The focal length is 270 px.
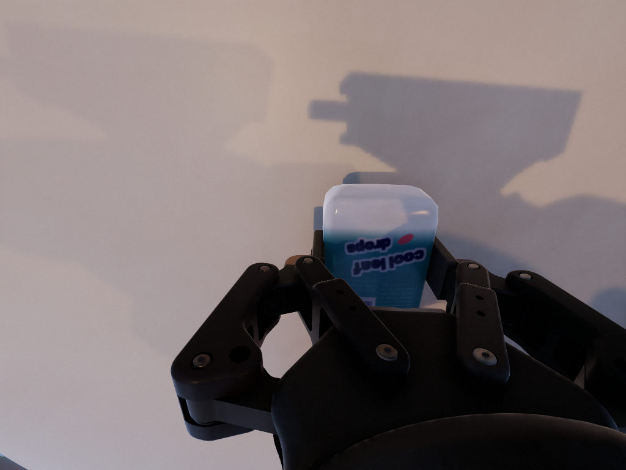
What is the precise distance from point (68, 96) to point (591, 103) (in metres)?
0.35

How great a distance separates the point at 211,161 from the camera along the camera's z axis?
8.08 inches

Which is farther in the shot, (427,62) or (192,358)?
(427,62)

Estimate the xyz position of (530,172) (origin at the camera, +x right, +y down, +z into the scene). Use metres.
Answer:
(0.160, -0.046, 0.202)

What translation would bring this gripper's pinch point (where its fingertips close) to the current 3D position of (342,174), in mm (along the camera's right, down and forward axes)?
(-13, -50, 36)

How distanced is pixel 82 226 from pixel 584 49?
383 mm

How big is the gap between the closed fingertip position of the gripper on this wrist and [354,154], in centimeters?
7.0

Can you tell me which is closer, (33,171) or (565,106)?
(565,106)

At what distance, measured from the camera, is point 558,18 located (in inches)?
6.42

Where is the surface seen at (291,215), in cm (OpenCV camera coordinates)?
(-1.8, -1.6, 22.2)

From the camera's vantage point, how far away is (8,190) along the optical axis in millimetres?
220

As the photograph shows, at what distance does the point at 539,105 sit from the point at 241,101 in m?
0.20

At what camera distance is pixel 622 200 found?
8.24 inches

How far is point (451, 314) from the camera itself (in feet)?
0.32

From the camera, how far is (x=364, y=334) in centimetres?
7.7

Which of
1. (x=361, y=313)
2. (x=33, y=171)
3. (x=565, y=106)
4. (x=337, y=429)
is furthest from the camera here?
(x=33, y=171)

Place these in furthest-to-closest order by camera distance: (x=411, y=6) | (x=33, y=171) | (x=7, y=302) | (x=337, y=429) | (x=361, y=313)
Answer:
(x=7, y=302) > (x=33, y=171) > (x=411, y=6) > (x=361, y=313) > (x=337, y=429)

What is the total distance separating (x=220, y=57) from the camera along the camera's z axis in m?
0.18

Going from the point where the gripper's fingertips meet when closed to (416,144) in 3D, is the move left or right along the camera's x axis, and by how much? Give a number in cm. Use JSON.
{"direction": "right", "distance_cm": 3.9}

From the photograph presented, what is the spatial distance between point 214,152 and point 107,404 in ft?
1.15

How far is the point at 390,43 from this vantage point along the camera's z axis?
0.560 ft

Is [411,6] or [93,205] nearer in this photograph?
[411,6]

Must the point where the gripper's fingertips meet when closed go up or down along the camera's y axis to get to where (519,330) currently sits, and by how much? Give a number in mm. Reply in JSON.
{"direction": "down", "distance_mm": 36}

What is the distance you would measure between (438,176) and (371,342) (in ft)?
0.55

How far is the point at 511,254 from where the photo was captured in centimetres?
23.2

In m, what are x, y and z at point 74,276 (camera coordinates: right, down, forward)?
(-0.221, 0.038, 0.255)

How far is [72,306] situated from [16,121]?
17.0cm
